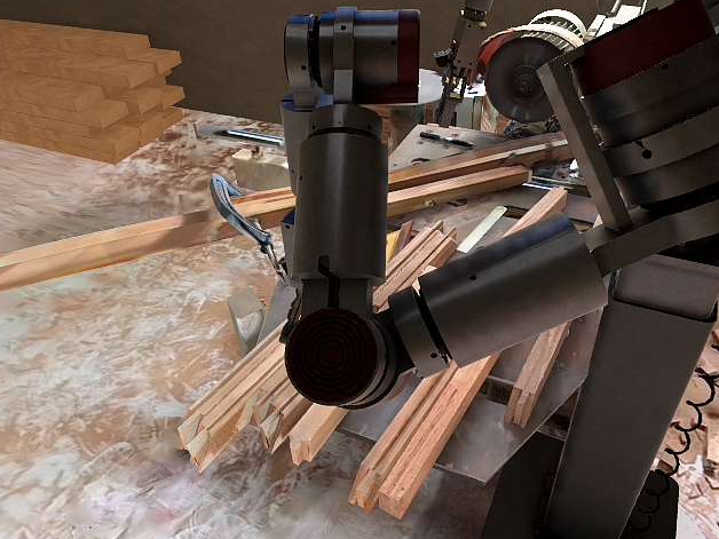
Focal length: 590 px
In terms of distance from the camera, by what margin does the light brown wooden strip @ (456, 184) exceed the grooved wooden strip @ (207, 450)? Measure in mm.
454 mm
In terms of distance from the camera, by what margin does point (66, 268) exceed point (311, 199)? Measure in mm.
617 mm
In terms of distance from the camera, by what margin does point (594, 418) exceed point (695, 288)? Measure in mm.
233 mm
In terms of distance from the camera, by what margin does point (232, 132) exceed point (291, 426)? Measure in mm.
912 mm
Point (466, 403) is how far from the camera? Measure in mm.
773 mm
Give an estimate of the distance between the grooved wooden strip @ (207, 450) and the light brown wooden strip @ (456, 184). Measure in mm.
711 mm
